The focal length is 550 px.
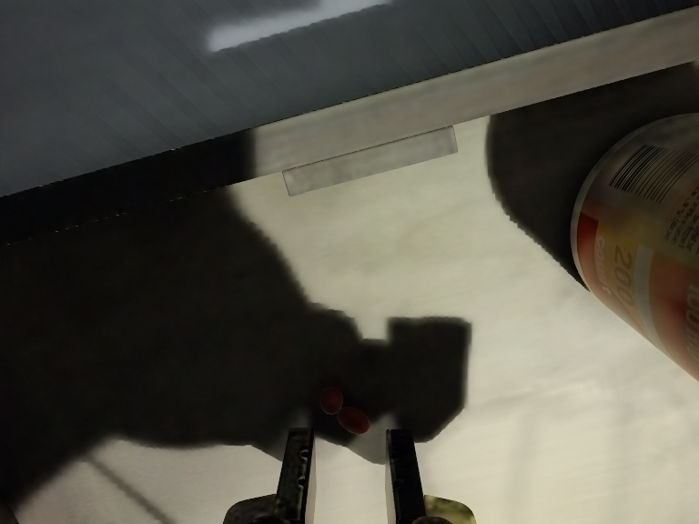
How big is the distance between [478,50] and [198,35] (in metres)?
0.071

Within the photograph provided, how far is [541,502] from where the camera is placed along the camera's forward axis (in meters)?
0.175

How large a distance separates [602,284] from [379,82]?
0.074m

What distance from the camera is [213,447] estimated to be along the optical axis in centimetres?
17.0

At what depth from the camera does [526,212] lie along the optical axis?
0.488 feet

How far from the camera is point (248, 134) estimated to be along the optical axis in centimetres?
9.5

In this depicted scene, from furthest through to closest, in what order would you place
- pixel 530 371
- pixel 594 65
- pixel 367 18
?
pixel 530 371, pixel 367 18, pixel 594 65

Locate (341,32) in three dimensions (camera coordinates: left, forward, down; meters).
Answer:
(0.002, 0.138, -0.058)

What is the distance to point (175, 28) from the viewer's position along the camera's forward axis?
138mm

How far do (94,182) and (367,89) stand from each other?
0.073m

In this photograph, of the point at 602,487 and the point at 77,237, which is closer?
the point at 77,237

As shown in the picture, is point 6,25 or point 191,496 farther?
point 191,496

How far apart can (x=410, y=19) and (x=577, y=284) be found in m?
0.084

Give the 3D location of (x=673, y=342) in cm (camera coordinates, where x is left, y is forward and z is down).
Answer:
(-6.1, 10.4, 1.5)

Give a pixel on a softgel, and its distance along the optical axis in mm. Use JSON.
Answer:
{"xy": [359, 423], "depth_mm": 161}

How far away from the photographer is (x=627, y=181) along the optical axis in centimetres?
12.2

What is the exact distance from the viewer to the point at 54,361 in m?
0.162

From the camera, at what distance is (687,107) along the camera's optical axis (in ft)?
0.461
